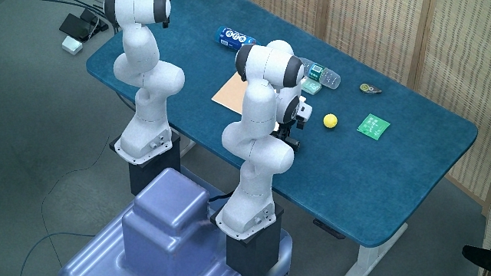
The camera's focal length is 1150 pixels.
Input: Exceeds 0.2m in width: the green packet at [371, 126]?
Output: nope
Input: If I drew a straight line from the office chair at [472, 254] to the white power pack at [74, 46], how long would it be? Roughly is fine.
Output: distance from the office chair at [472, 254] to the white power pack at [74, 46] is roughly 2.3m
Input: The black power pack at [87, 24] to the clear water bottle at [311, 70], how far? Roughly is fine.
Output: The distance from the black power pack at [87, 24] to the clear water bottle at [311, 70] is 1.6m.
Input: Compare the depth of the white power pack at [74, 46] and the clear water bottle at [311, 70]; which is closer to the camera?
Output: Of the clear water bottle at [311, 70] and the white power pack at [74, 46], the one nearer the lens is the clear water bottle.
